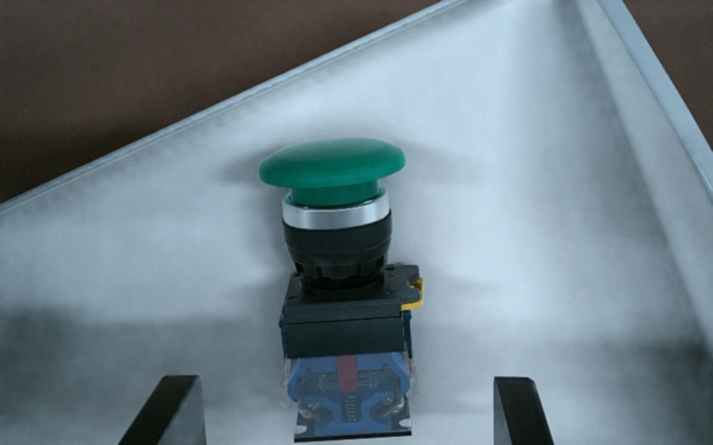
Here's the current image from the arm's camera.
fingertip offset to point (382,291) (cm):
right by 0; up by 1; forward by 6
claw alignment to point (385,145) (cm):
right by 0; up by 5
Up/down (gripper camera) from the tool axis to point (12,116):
up
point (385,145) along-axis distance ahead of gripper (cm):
6
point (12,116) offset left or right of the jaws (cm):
left by 15
